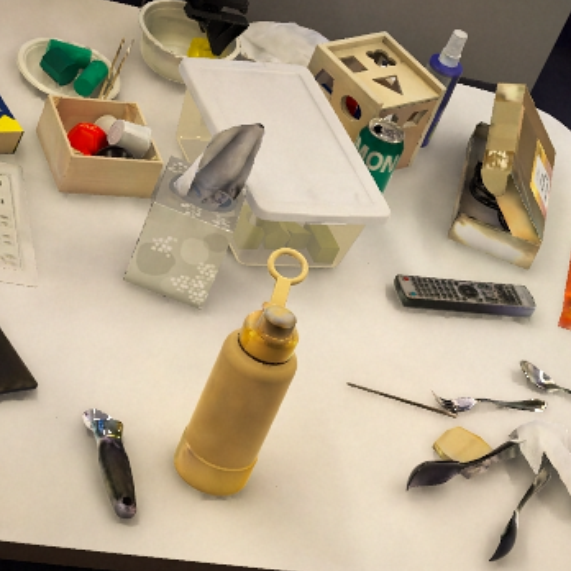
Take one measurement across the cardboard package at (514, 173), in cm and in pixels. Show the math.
True size ~ 13.2 cm
Opposite edges: (462, 162), (550, 182)
Size in the image = sqrt((550 - 462)**2 + (182 - 162)**2) = 90 px
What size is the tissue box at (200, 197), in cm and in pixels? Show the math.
True size ~ 23.7 cm
Opposite edges: (163, 295), (226, 129)
Size in the image = sqrt((226 - 163)**2 + (295 - 129)**2) = 178 px
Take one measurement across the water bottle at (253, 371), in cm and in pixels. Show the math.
True size ~ 30.1 cm
Opposite edges: (200, 491), (304, 257)
Size in the image = sqrt((304 - 200)**2 + (491 - 257)**2) = 256 px
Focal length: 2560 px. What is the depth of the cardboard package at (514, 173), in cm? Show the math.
Distance = focal length * true size / size in the image = 2560 * 13.2 / 90 = 375.5 cm
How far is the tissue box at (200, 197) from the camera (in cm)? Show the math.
Distance = focal length * true size / size in the image = 2560 * 23.7 / 178 = 340.9 cm
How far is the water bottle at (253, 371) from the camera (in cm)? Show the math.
Distance = focal length * true size / size in the image = 2560 * 30.1 / 256 = 301.0 cm
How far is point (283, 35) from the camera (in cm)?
377.8
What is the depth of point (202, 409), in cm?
297.1
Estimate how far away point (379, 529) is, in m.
3.07
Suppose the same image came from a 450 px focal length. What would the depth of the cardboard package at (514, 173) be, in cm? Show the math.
Distance = focal length * true size / size in the image = 450 * 13.2 / 90 = 66.0 cm
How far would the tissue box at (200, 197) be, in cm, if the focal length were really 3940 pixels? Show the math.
Distance = focal length * true size / size in the image = 3940 * 23.7 / 178 = 524.6 cm
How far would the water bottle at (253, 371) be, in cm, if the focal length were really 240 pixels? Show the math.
Distance = focal length * true size / size in the image = 240 * 30.1 / 256 = 28.2 cm
